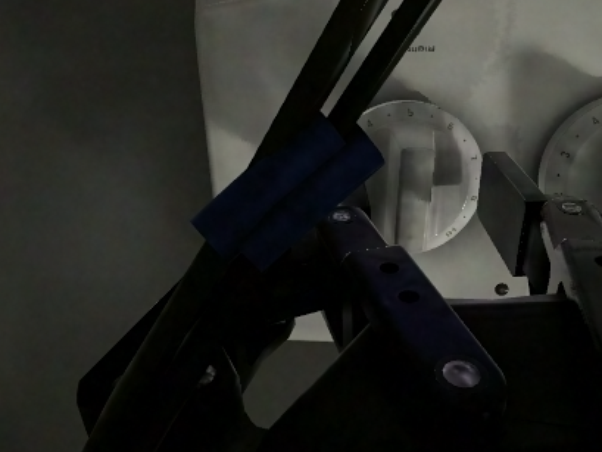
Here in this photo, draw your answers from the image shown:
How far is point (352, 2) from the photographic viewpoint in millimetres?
61

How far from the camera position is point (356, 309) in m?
0.105

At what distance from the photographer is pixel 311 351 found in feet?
0.983

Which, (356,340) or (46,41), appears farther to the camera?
(46,41)

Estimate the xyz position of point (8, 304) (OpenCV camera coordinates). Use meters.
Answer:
(-0.167, 0.044, 0.316)

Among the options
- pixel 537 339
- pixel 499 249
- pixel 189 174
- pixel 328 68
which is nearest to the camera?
pixel 328 68

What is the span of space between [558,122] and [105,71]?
23.5 centimetres

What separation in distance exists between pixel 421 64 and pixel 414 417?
0.438 feet

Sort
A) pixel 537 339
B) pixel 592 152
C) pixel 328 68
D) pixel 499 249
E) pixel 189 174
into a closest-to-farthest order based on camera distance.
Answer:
1. pixel 328 68
2. pixel 537 339
3. pixel 499 249
4. pixel 592 152
5. pixel 189 174

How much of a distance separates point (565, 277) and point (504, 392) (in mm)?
36

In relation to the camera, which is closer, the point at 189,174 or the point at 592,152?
the point at 592,152

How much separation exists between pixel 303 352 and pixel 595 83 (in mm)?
193

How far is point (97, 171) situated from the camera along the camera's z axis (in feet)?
1.008

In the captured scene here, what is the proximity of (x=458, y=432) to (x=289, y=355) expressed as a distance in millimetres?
235

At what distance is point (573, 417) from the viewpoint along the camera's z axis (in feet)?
0.247

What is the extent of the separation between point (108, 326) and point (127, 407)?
0.842 ft

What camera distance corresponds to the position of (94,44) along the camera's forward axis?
30.4 centimetres

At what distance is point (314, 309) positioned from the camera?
12.8cm

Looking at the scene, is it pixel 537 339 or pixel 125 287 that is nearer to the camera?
pixel 537 339

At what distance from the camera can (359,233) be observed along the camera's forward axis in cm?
11.8

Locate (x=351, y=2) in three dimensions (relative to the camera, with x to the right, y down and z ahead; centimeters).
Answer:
(0.6, -2.5, 6.1)

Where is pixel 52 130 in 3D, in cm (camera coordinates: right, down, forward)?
(-13.9, -5.4, 30.9)

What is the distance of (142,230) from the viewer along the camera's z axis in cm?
30.6
